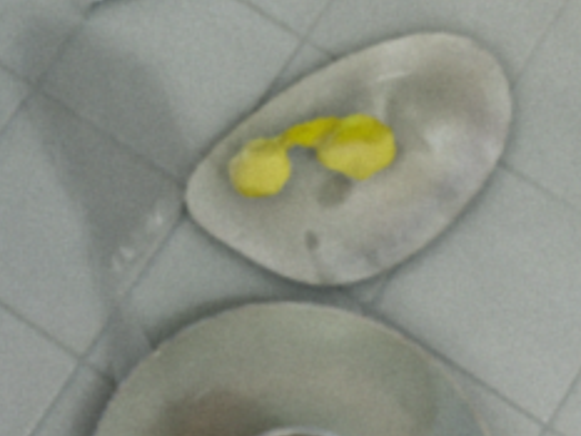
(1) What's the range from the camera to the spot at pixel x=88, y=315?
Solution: 32.7 inches
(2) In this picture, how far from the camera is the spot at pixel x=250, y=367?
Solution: 32.5 inches
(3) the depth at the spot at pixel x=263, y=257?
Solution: 32.8 inches
